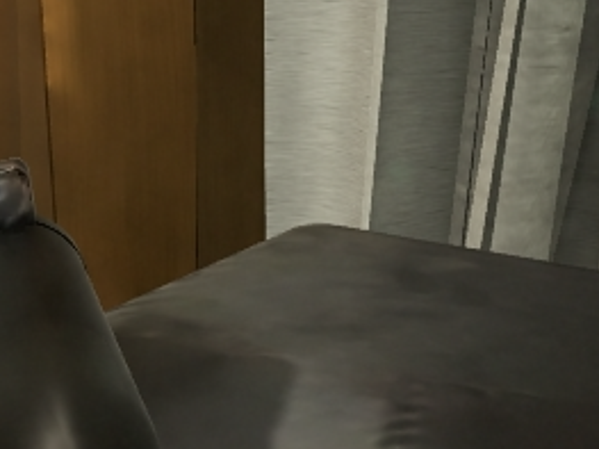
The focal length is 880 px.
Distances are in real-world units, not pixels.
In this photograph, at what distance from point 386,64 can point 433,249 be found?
574mm

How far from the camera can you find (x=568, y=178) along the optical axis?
0.82 metres

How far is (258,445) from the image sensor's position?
208 mm

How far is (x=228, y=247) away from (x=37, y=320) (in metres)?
1.75

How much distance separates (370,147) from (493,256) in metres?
0.54

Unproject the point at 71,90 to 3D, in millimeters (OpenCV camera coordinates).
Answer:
(-407, -241, 1544)

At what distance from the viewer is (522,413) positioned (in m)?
0.23

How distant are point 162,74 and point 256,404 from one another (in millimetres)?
1521

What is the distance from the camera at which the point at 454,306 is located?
0.30 meters

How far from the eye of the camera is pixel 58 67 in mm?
1514

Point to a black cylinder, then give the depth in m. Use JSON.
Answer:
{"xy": [89, 429], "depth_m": 0.138}

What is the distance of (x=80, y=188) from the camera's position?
160.0cm

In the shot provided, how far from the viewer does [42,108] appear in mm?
1506

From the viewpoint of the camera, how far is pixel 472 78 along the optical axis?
0.91 metres

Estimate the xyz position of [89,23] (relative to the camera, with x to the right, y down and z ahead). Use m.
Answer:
(-0.372, -0.356, 1.546)
